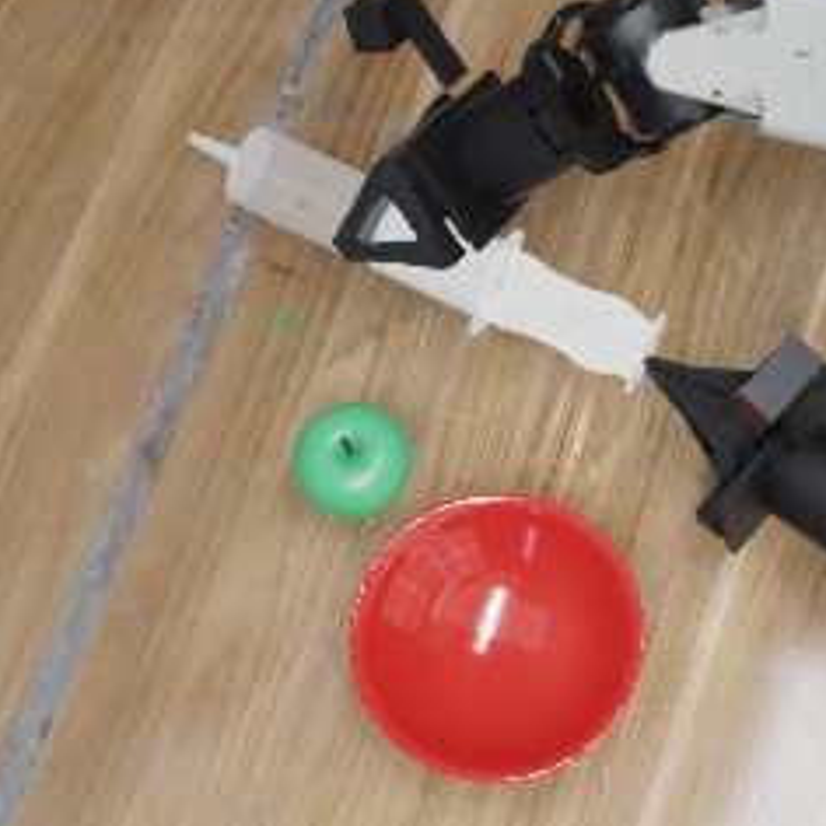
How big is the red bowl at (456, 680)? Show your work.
Real size ~ 16.2 cm
Edge pixels: (350, 638), (644, 638)
Size in the image = 644 - 350 = 294 px
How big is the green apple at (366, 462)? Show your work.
Real size ~ 6.6 cm
Edge pixels: (294, 462), (413, 462)
Size in the image = 413 - 294 = 119 px
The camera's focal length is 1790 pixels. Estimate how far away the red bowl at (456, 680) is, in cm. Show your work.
Depth = focal length * real size / size in the image = 1790 * 16.2 / 294 = 98.6 cm
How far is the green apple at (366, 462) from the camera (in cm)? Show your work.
Depth = focal length * real size / size in the image = 1790 * 6.6 / 119 = 99.3 cm
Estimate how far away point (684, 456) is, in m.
1.086
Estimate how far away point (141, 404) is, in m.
1.085
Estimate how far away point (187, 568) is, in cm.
105.5
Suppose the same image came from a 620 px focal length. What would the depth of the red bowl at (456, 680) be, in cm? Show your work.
Depth = focal length * real size / size in the image = 620 * 16.2 / 294 = 34.2 cm
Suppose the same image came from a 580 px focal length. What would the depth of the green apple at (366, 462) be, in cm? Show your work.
Depth = focal length * real size / size in the image = 580 * 6.6 / 119 = 32.2 cm
